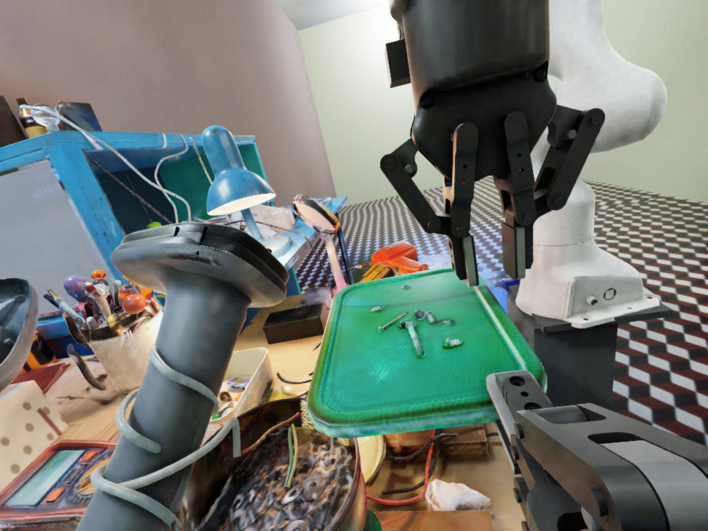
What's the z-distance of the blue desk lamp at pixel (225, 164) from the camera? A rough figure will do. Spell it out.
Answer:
Fifty-three centimetres.
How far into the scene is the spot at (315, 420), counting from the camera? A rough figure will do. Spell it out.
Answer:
Seventeen centimetres.
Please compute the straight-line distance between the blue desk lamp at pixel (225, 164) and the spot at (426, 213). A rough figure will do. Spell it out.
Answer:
Forty-four centimetres.
